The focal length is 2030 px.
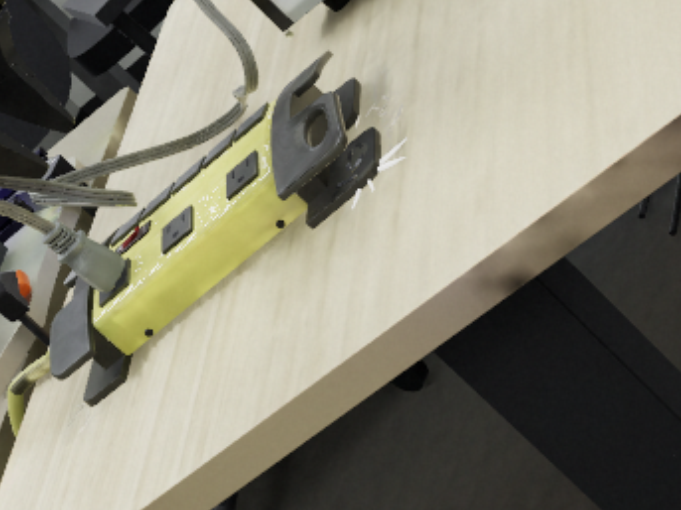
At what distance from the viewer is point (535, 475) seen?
2542mm

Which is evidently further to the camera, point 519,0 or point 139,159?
point 139,159

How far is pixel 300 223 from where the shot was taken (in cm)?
123.3

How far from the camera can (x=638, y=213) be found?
2.835 m

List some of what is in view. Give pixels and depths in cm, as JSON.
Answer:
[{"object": "gray cord", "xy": [70, 191], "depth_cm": 129.0}, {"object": "gray plug", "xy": [108, 264], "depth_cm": 127.2}, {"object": "yellow power strip", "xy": [269, 195], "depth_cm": 122.6}]

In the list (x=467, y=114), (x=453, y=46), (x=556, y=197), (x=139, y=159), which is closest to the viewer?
(x=556, y=197)

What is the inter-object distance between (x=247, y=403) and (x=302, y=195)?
6.94 inches

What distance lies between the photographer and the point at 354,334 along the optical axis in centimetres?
105.3

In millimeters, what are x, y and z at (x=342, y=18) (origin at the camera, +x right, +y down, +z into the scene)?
(1, -172, 1474)

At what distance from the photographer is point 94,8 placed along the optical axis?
288.9 cm

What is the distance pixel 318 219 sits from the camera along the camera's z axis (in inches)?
47.42

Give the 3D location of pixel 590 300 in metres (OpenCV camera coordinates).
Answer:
(0.147, 0.027, 1.193)

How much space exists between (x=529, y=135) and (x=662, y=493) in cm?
27.5

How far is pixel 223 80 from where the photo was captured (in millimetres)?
1599

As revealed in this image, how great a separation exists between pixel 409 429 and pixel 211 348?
1.716 metres

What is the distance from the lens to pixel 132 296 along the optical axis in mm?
1264

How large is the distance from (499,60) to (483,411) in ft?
5.330

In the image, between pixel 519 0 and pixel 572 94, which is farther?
pixel 519 0
